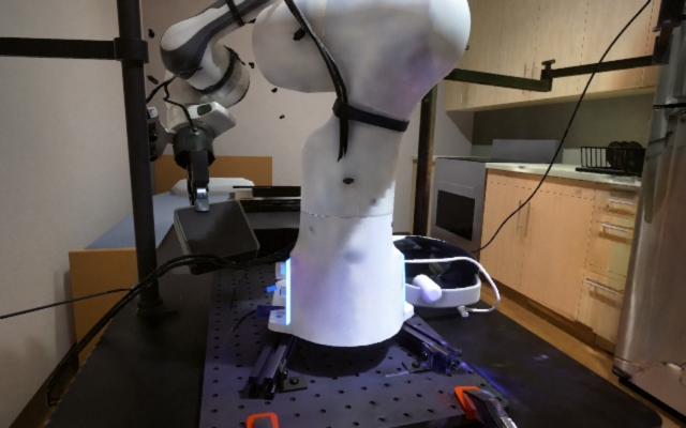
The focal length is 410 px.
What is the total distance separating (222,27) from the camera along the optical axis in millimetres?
701

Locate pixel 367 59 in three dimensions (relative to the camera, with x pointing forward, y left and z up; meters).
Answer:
(0.388, -0.023, 0.147)

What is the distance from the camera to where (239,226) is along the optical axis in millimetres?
720

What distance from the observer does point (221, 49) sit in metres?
0.75

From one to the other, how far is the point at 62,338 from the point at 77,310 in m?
0.14

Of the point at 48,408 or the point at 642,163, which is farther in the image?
the point at 642,163

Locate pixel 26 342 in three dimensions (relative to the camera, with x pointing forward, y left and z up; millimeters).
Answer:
(1376, 1066, -435)

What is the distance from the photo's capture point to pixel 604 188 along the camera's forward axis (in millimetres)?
1967

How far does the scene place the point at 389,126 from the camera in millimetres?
422

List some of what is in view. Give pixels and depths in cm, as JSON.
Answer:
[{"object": "dish rack", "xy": [629, 166], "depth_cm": 184.8}]

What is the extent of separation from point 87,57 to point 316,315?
1.605ft

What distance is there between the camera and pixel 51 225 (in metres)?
1.58

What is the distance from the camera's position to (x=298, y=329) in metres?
0.46

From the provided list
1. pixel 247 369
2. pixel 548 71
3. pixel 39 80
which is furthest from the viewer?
pixel 39 80

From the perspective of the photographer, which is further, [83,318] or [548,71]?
[83,318]

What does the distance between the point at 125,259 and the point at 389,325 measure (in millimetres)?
1518

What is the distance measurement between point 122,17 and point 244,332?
1.529 ft

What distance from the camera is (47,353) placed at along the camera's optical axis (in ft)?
5.02
